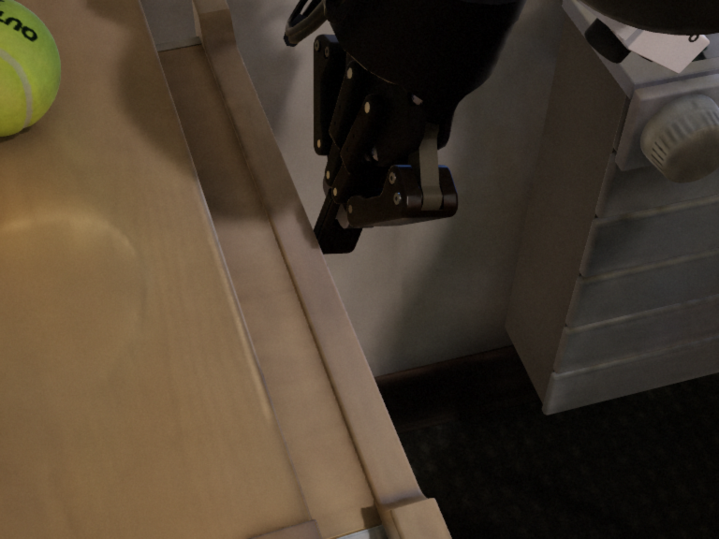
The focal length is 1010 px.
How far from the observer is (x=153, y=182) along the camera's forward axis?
477 mm

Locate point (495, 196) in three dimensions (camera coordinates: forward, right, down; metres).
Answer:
(0.977, 0.132, -0.071)

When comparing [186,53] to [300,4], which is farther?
[186,53]

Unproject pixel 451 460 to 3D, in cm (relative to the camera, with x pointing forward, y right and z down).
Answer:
(121.9, 11.1, 23.1)

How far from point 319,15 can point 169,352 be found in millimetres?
150

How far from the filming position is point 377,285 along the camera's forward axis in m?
1.028

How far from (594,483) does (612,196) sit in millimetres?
503

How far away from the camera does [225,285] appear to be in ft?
1.431

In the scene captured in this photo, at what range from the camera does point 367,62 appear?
413mm

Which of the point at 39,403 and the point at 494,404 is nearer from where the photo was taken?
the point at 39,403

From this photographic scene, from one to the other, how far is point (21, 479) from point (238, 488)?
0.080 meters

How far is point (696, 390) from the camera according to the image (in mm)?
1295

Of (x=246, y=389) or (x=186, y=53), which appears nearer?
(x=246, y=389)

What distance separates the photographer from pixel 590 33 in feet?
1.416

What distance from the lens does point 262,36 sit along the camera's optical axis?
0.764 meters

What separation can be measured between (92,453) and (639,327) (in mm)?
710

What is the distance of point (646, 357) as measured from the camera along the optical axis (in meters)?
1.033
